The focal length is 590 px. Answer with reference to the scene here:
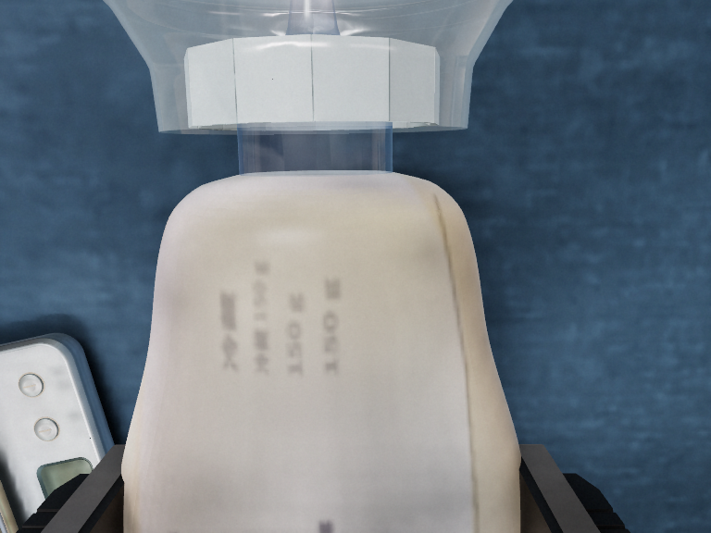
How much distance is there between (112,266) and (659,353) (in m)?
0.14

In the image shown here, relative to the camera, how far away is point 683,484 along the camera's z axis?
16.3cm

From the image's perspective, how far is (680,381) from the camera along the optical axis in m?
0.16

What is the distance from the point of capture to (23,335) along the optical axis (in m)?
0.16

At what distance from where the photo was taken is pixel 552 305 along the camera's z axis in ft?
0.50

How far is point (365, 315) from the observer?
7.7 cm

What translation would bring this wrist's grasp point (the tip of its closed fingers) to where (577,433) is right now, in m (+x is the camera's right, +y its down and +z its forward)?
(0.065, 0.004, 0.053)

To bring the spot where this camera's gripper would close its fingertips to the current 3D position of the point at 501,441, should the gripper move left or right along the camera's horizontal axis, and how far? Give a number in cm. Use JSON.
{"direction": "right", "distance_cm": 2.7}

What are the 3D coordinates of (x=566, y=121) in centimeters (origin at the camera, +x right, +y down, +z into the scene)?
(5.2, -3.6, 14.5)

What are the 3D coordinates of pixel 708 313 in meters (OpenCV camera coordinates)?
(0.092, 0.012, 0.153)

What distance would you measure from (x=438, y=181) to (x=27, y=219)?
10.5 cm

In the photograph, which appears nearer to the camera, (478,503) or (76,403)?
(478,503)

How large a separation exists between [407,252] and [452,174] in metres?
0.07

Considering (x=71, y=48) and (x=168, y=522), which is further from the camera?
(x=71, y=48)

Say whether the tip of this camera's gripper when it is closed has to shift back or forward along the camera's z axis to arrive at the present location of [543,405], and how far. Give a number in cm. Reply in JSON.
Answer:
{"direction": "forward", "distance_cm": 5.1}

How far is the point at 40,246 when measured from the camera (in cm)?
15.2

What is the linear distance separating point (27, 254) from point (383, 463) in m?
0.12

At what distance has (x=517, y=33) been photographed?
14.1 cm

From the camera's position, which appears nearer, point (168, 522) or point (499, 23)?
point (168, 522)

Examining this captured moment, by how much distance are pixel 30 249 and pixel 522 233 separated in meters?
0.13

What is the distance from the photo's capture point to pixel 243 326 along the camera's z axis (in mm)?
78

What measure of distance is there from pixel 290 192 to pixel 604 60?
102mm

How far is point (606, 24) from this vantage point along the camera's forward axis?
14.1 centimetres

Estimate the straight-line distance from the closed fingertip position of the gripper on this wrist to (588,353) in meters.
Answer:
0.08

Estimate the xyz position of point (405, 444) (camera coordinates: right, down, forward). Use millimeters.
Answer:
(7, 24, 80)
